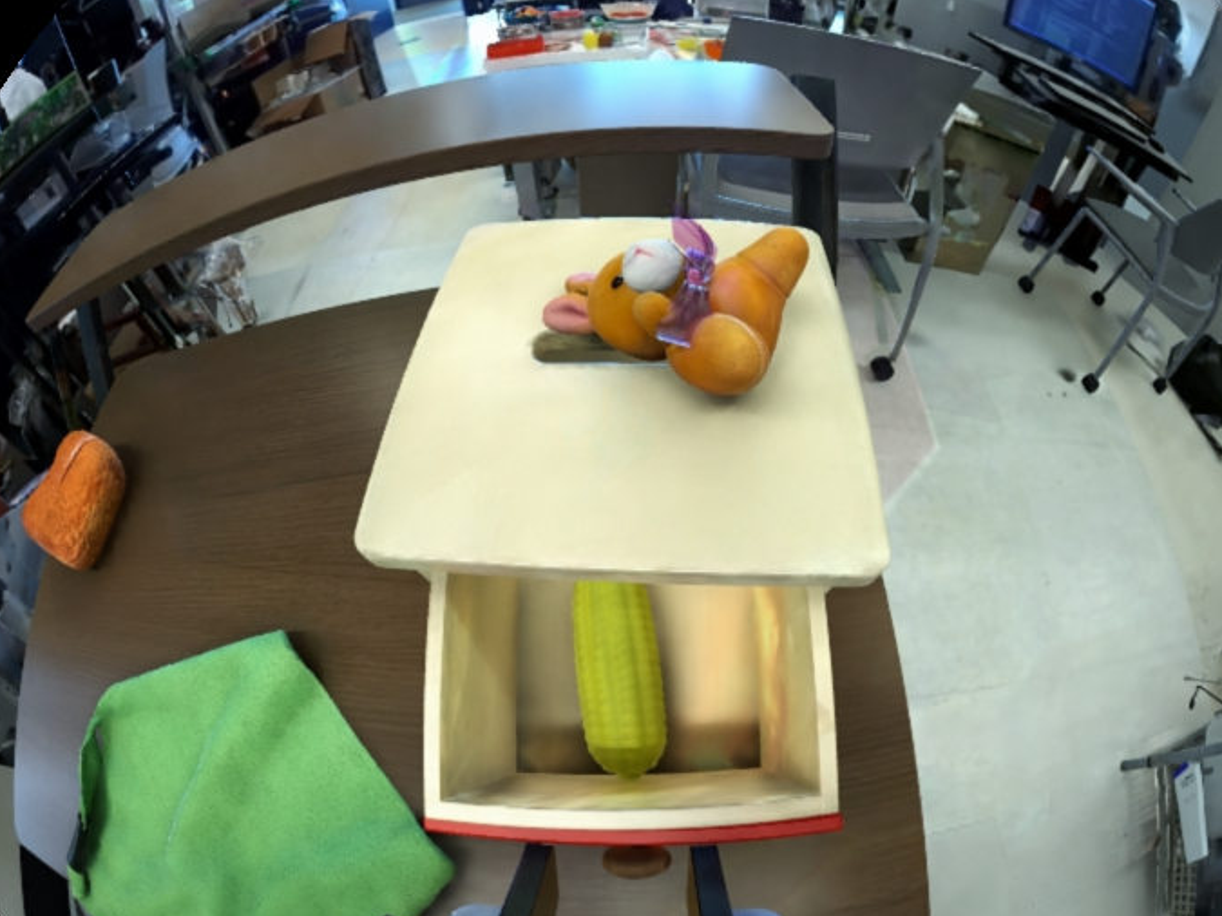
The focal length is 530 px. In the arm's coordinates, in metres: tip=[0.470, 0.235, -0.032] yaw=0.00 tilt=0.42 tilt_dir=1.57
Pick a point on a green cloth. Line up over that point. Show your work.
Green cloth: pixel (207, 878)
Where the gripper would land: (625, 857)
Error right in the picture ≈ -0.216 m
Error up in the picture ≈ -0.064 m
Picture right, in the arm's axes = (cos(yaw), sin(yaw)) = (cos(0.00), sin(0.00)) = (1.000, 0.000)
Picture up, in the arm's axes = (-sin(yaw), cos(yaw)) = (0.000, 1.000)
Move = error right × picture right + error up × picture up = -0.216 × (1.000, 0.000) + (-0.064) × (0.000, 1.000) = (-0.216, -0.064) m
Goal = tip + move = (0.470, 0.235) + (-0.216, -0.064) = (0.254, 0.171) m
Length of the move = √((-0.216)² + (-0.064)²) = 0.225 m
Lined up already (within 0.02 m)? 0.225 ≥ 0.02, so no
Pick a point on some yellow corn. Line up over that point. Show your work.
Yellow corn: pixel (623, 659)
Where the gripper would land: (625, 857)
Error right in the picture ≈ -0.002 m
Error up in the picture ≈ 0.070 m
Picture right, in the arm's axes = (cos(yaw), sin(yaw)) = (cos(0.00), sin(0.00)) = (1.000, 0.000)
Picture up, in the arm's axes = (-sin(yaw), cos(yaw)) = (0.000, 1.000)
Move = error right × picture right + error up × picture up = -0.002 × (1.000, 0.000) + 0.070 × (0.000, 1.000) = (-0.002, 0.070) m
Goal = tip + move = (0.470, 0.235) + (-0.002, 0.070) = (0.468, 0.305) m
Length of the move = √((-0.002)² + 0.070²) = 0.070 m
Lined up already (within 0.02 m)? 0.070 ≥ 0.02, so no
